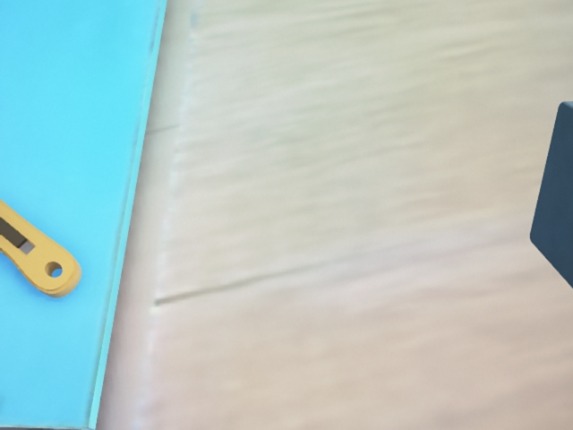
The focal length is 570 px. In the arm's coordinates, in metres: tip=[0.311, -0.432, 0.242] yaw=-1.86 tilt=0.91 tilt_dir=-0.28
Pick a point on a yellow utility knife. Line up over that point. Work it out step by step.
Yellow utility knife: at (17, 240)
Spot straight below the gripper: (264, 392)
Error right in the image ≈ -0.115 m
Error up in the image ≈ 0.069 m
Image right, in the arm's axes = (cos(yaw), sin(yaw)) = (cos(-1.86), sin(-1.86)) = (-0.285, -0.958)
Image up, in the arm's axes = (-sin(yaw), cos(yaw)) = (0.958, -0.285)
Move = error right × image right + error up × image up = -0.115 × (-0.285, -0.958) + 0.069 × (0.958, -0.285) = (0.099, 0.091) m
Target = tip + move = (0.311, -0.432) + (0.099, 0.091) = (0.410, -0.341) m
Length of the move = √(0.099² + 0.091²) = 0.134 m
Lined up before moving (within 0.02 m)? 0.134 ≥ 0.02, so no
